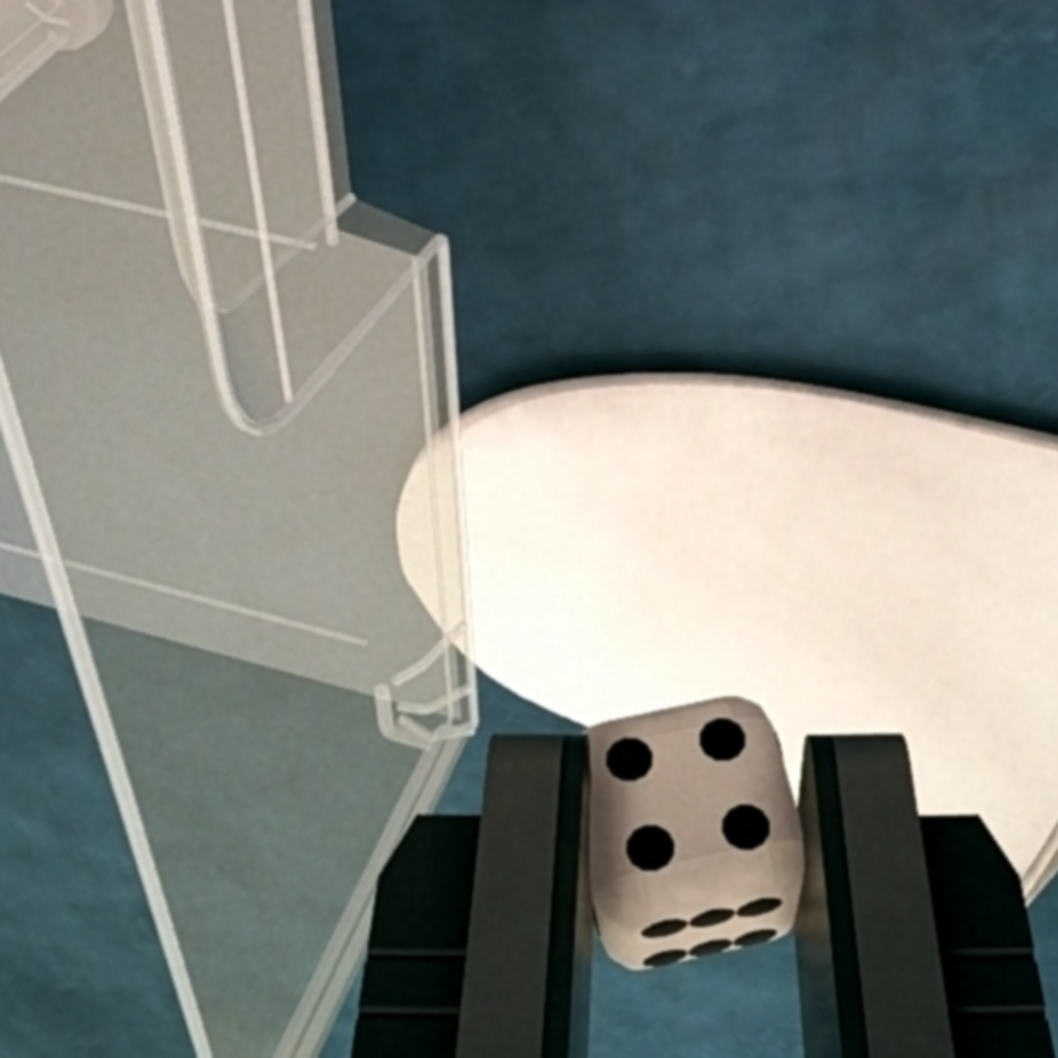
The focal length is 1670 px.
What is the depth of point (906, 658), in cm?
30.6
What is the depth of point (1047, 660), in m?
0.298
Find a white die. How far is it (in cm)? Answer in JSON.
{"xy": [715, 816], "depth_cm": 12.0}
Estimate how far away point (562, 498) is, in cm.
32.2
